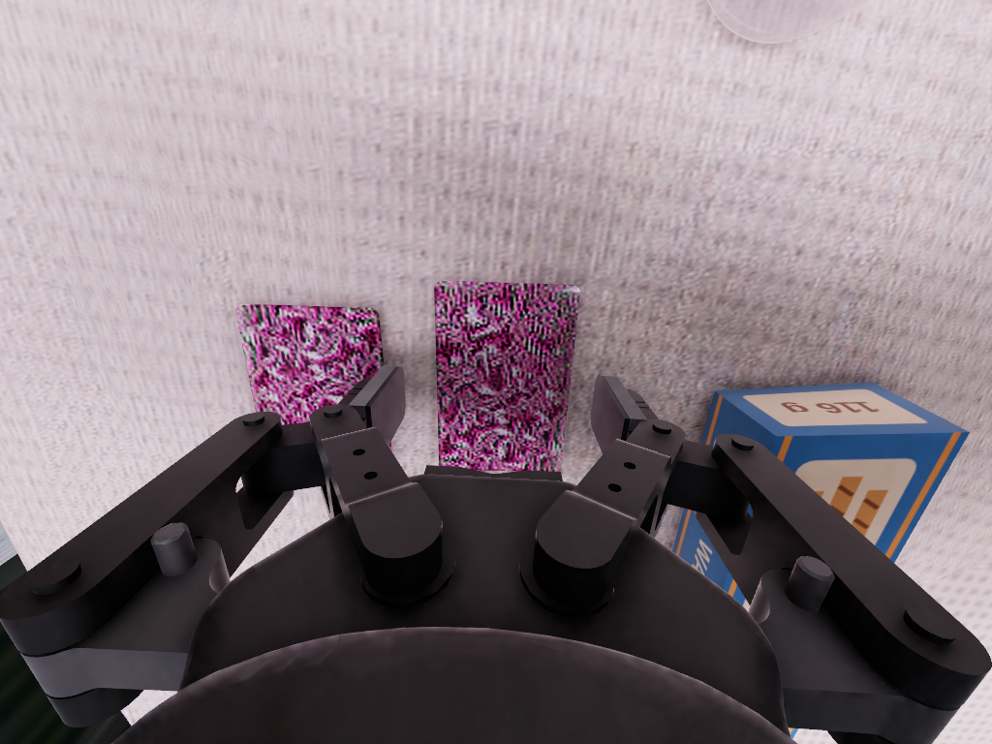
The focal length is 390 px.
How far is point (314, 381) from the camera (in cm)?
16.5
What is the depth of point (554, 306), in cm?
15.3
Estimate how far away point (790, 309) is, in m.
0.155
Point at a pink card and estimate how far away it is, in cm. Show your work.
Location: (500, 351)
Opposite edges: (436, 374), (570, 379)
Span in pixels = √((570 - 436)² + (379 - 374)²) = 134 px
True span ≈ 5.7 cm
Depth = focal length · true span / span in pixels = 390 · 5.7 / 134 = 16.6 cm
